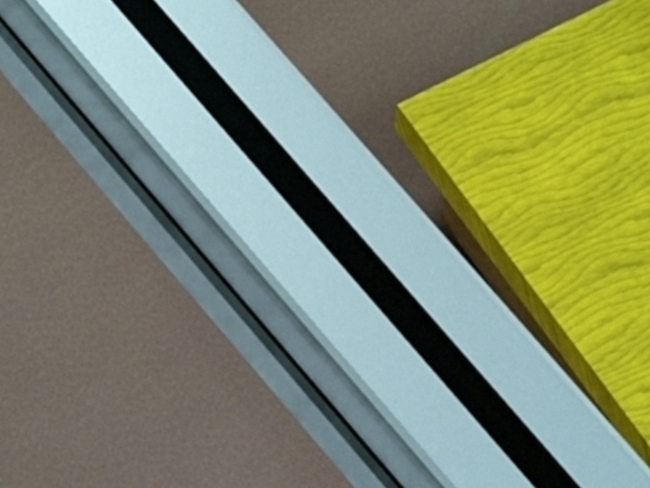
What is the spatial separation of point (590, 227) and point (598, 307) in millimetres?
43

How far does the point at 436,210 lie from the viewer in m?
2.547

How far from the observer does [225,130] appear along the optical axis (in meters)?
1.162

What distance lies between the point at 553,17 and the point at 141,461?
0.327 m

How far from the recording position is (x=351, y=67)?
2589 millimetres

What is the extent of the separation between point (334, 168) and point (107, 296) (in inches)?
53.52

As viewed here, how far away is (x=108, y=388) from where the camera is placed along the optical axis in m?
2.483

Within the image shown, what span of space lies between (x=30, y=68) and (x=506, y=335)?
13.4 centimetres

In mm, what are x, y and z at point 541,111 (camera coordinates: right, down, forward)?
(101, -62, 2477)

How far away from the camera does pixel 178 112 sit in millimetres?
1161

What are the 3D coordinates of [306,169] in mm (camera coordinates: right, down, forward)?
(-4, -16, 1155)

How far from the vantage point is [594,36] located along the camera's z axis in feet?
8.207

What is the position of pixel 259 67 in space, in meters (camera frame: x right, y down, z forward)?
(-0.014, -0.039, 1.168)

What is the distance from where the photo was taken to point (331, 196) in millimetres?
1151

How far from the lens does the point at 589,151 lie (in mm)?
2466

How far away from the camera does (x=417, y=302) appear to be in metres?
1.139
